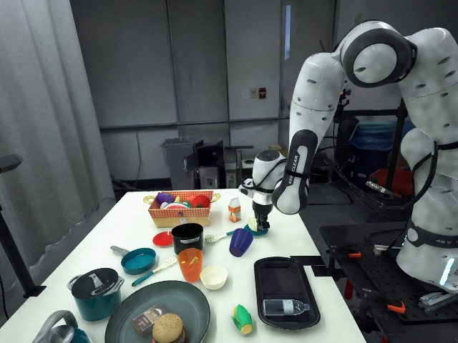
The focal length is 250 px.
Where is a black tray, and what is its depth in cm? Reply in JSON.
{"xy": [270, 284], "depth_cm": 75.7}
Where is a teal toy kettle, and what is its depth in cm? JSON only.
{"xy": [65, 314], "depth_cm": 54.9}
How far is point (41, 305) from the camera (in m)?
0.72
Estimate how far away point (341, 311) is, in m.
0.66
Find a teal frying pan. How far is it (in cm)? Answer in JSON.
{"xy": [142, 259], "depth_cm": 88.5}
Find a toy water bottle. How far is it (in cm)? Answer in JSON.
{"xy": [298, 307], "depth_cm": 64.2}
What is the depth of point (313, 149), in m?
0.61
